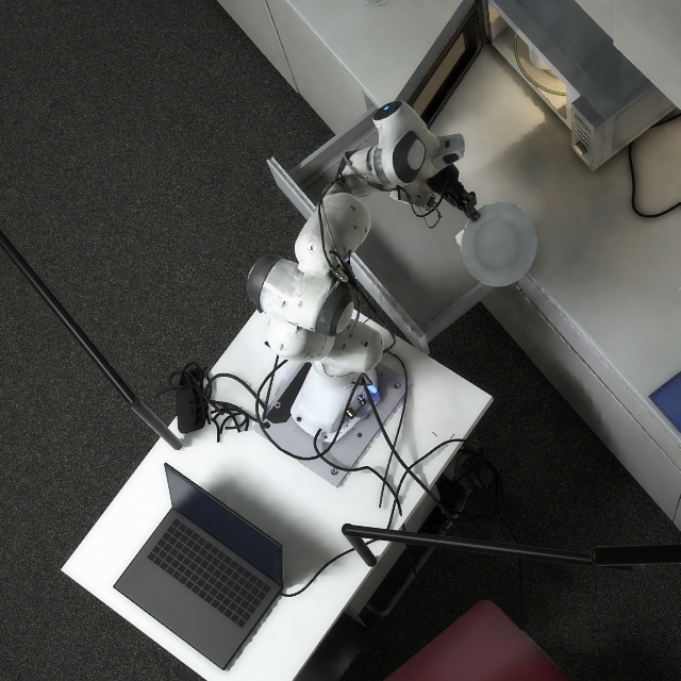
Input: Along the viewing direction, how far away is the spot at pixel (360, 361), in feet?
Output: 10.9 ft.
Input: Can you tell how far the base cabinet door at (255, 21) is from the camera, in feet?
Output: 14.7 ft.
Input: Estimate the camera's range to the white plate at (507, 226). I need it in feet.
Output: 11.5 ft.
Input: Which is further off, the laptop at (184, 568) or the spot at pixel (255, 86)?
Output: The spot at pixel (255, 86).
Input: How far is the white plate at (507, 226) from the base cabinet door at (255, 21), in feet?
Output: 4.3 ft.
